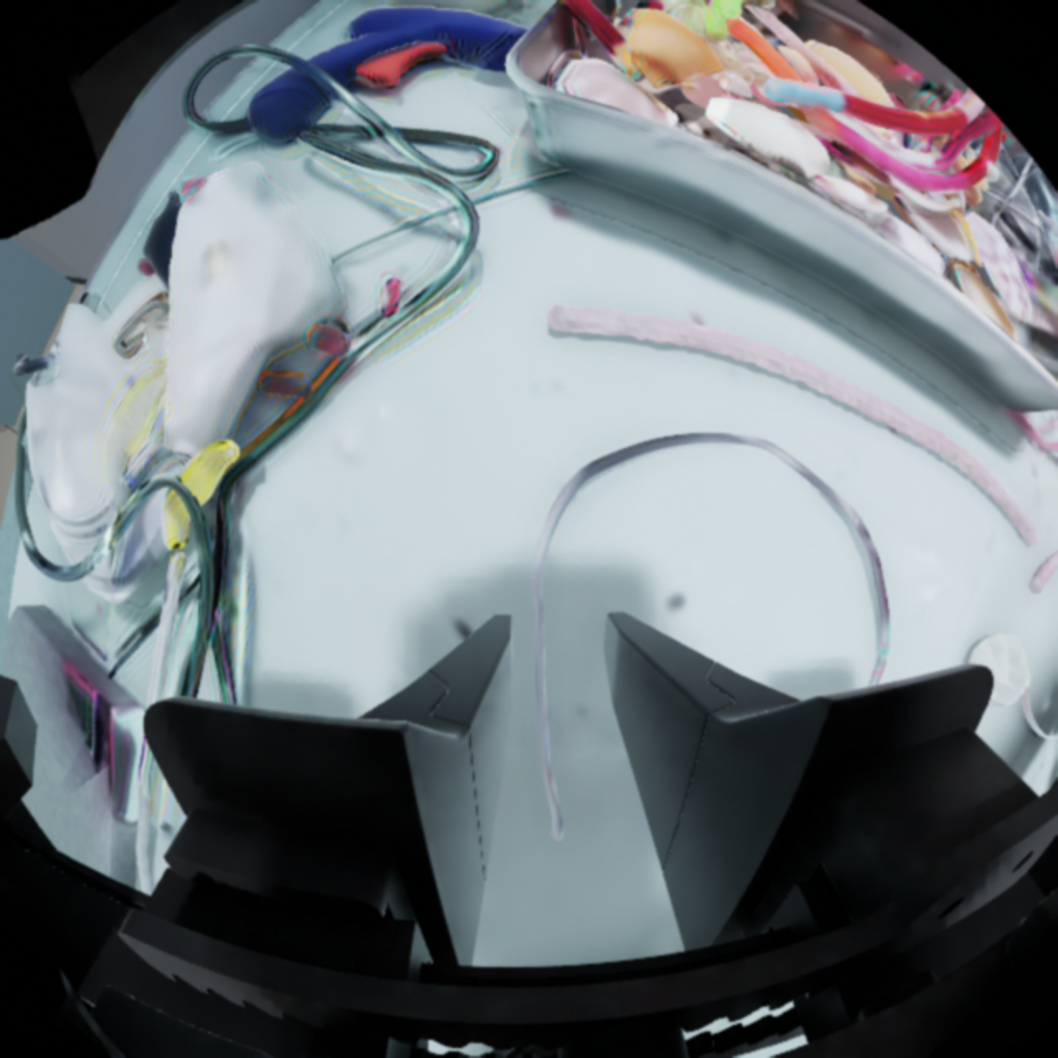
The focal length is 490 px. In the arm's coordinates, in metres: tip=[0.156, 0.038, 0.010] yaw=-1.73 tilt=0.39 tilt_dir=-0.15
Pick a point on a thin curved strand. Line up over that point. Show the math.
Thin curved strand: pixel (586, 475)
Spot straight below the gripper: (552, 625)
Offset right in the picture: about 0.010 m
Offset up in the picture: about 0.040 m
Picture right, in the arm's axes = (cos(yaw), sin(yaw)) = (cos(-1.73), sin(-1.73)) = (-0.159, -0.987)
Picture up, in the arm's axes = (-sin(yaw), cos(yaw)) = (0.987, -0.159)
Move = offset right * picture right + offset up * picture up = 0.010 * (-0.159, -0.987) + 0.040 * (0.987, -0.159) = (0.038, -0.016) m
Goal = tip + move = (0.156, 0.038) + (0.038, -0.016) = (0.194, 0.022) m
Length of the move = sqrt(0.038^2 + (-0.016)^2) = 0.041 m
Lined up to begin with (within 0.02 m)? 0.041 >= 0.02, so no
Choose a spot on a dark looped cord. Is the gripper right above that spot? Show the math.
Dark looped cord: pixel (204, 544)
Spot straight below the gripper: (552, 625)
Offset right in the picture: about -0.094 m
Offset up in the picture: about 0.021 m
Picture right, in the arm's axes = (cos(yaw), sin(yaw)) = (cos(-1.73), sin(-1.73)) = (-0.159, -0.987)
Picture up, in the arm's axes = (-sin(yaw), cos(yaw)) = (0.987, -0.159)
Move = offset right * picture right + offset up * picture up = -0.094 * (-0.159, -0.987) + 0.021 * (0.987, -0.159) = (0.036, 0.089) m
Goal = tip + move = (0.156, 0.038) + (0.036, 0.089) = (0.192, 0.127) m
Length of the move = sqrt(0.036^2 + 0.089^2) = 0.096 m
Lined up (within 0.02 m)? 0.096 >= 0.02, so no
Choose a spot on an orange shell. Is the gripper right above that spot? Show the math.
Orange shell: pixel (647, 28)
Spot straight below the gripper: (552, 625)
Offset right in the picture: about 0.040 m
Offset up in the picture: about 0.212 m
Picture right, in the arm's axes = (cos(yaw), sin(yaw)) = (cos(-1.73), sin(-1.73)) = (-0.159, -0.987)
Picture up, in the arm's axes = (-sin(yaw), cos(yaw)) = (0.987, -0.159)
Move = offset right * picture right + offset up * picture up = 0.040 * (-0.159, -0.987) + 0.212 * (0.987, -0.159) = (0.203, -0.073) m
Goal = tip + move = (0.156, 0.038) + (0.203, -0.073) = (0.359, -0.035) m
Length of the move = sqrt(0.203^2 + (-0.073)^2) = 0.216 m
Lined up (within 0.02 m)? 0.216 >= 0.02, so no
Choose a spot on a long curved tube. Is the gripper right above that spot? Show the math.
Long curved tube: pixel (812, 100)
Spot straight below the gripper: (552, 625)
Offset right in the picture: about 0.102 m
Offset up in the picture: about 0.185 m
Picture right, in the arm's axes = (cos(yaw), sin(yaw)) = (cos(-1.73), sin(-1.73)) = (-0.159, -0.987)
Picture up, in the arm's axes = (-sin(yaw), cos(yaw)) = (0.987, -0.159)
Move = offset right * picture right + offset up * picture up = 0.102 * (-0.159, -0.987) + 0.185 * (0.987, -0.159) = (0.166, -0.130) m
Goal = tip + move = (0.156, 0.038) + (0.166, -0.130) = (0.322, -0.092) m
Length of the move = sqrt(0.166^2 + (-0.130)^2) = 0.211 m
Lined up (within 0.02 m)? 0.211 >= 0.02, so no
